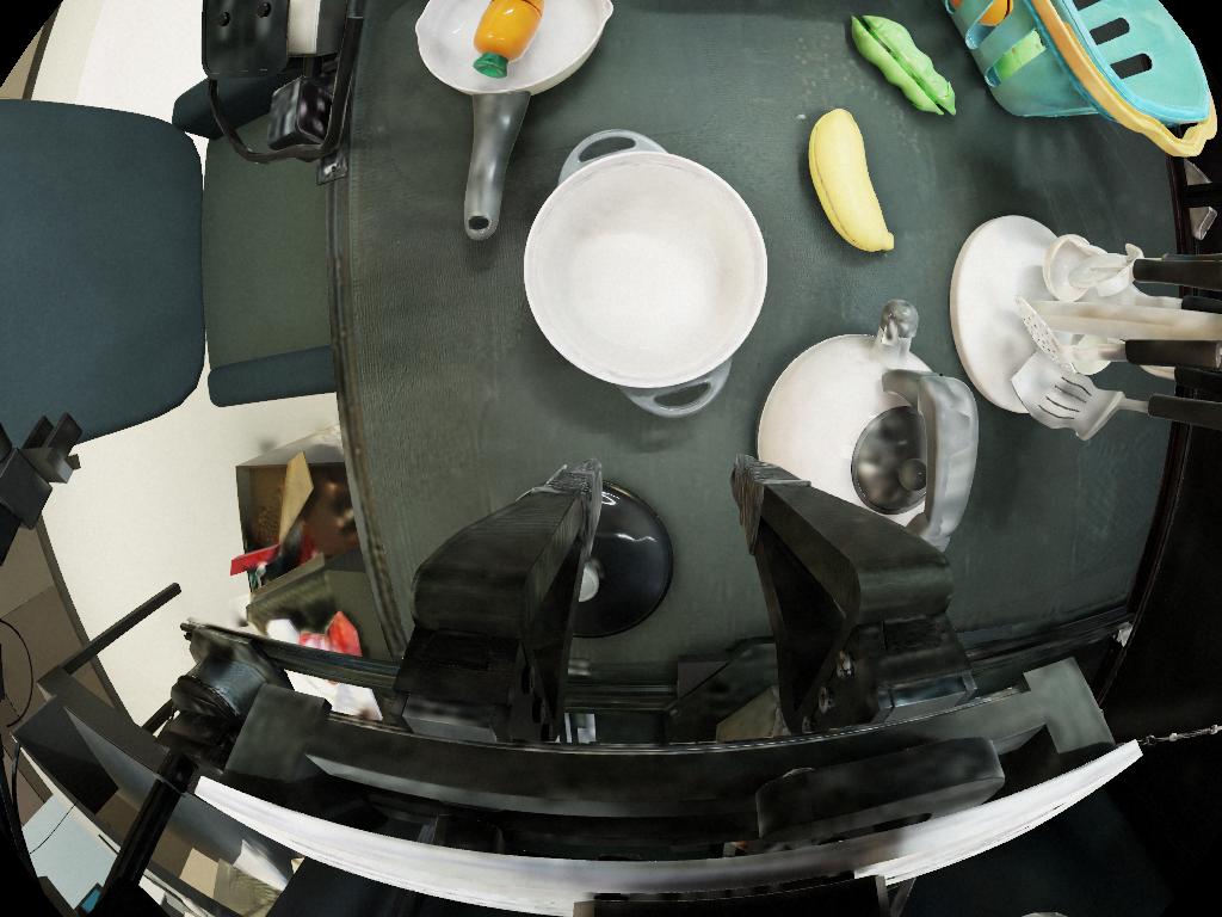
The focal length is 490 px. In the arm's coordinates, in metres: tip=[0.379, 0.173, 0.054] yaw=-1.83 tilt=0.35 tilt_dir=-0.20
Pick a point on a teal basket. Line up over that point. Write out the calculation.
Teal basket: at (1028, 88)
Where the gripper would land: (659, 408)
Offset right in the picture ~ 0.243 m
Offset up in the picture ~ 0.218 m
Picture right, in the arm's axes = (cos(yaw), sin(yaw)) = (cos(-1.83), sin(-1.83)) = (-0.256, -0.967)
Picture up, in the arm's axes = (-sin(yaw), cos(yaw)) = (0.967, -0.256)
Move = offset right * picture right + offset up * picture up = 0.243 * (-0.256, -0.967) + 0.218 * (0.967, -0.256) = (0.149, -0.291) m
New position = tip + move = (0.379, 0.173) + (0.149, -0.291) = (0.528, -0.118) m
Distance to move = sqrt(0.149**2 + (-0.291)**2) = 0.327 m
Already lined up (within 0.02 m)? 0.327 >= 0.02, so no
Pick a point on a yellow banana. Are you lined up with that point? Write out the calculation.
Yellow banana: at (827, 139)
Where the gripper would land: (659, 408)
Offset right in the picture ~ 0.096 m
Offset up in the picture ~ 0.152 m
Picture right, in the arm's axes = (cos(yaw), sin(yaw)) = (cos(-1.83), sin(-1.83)) = (-0.256, -0.967)
Picture up, in the arm's axes = (-sin(yaw), cos(yaw)) = (0.967, -0.256)
Move = offset right * picture right + offset up * picture up = 0.096 * (-0.256, -0.967) + 0.152 * (0.967, -0.256) = (0.122, -0.132) m
New position = tip + move = (0.379, 0.173) + (0.122, -0.132) = (0.501, 0.041) m
Distance to move = sqrt(0.122**2 + (-0.132)**2) = 0.180 m
Lined up (within 0.02 m)? 0.180 >= 0.02, so no
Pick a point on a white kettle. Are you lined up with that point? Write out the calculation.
White kettle: at (850, 376)
Where the gripper would land: (659, 408)
Offset right in the picture ~ 0.097 m
Offset up in the picture ~ 0.019 m
Picture right, in the arm's axes = (cos(yaw), sin(yaw)) = (cos(-1.83), sin(-1.83)) = (-0.256, -0.967)
Picture up, in the arm's axes = (-sin(yaw), cos(yaw)) = (0.967, -0.256)
Move = offset right * picture right + offset up * picture up = 0.097 * (-0.256, -0.967) + 0.019 * (0.967, -0.256) = (-0.006, -0.099) m
New position = tip + move = (0.379, 0.173) + (-0.006, -0.099) = (0.373, 0.074) m
Distance to move = sqrt((-0.006)**2 + (-0.099)**2) = 0.099 m
Lined up (within 0.02 m)? 0.099 >= 0.02, so no
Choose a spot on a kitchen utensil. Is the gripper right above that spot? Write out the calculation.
Kitchen utensil: at (1117, 278)
Where the gripper would land: (659, 408)
Offset right in the picture ~ 0.224 m
Offset up in the picture ~ 0.084 m
Picture right, in the arm's axes = (cos(yaw), sin(yaw)) = (cos(-1.83), sin(-1.83)) = (-0.256, -0.967)
Picture up, in the arm's axes = (-sin(yaw), cos(yaw)) = (0.967, -0.256)
Move = offset right * picture right + offset up * picture up = 0.224 * (-0.256, -0.967) + 0.084 * (0.967, -0.256) = (0.024, -0.238) m
New position = tip + move = (0.379, 0.173) + (0.024, -0.238) = (0.403, -0.065) m
Distance to move = sqrt(0.024**2 + (-0.238)**2) = 0.239 m
Lined up (within 0.02 m)? 0.239 >= 0.02, so no
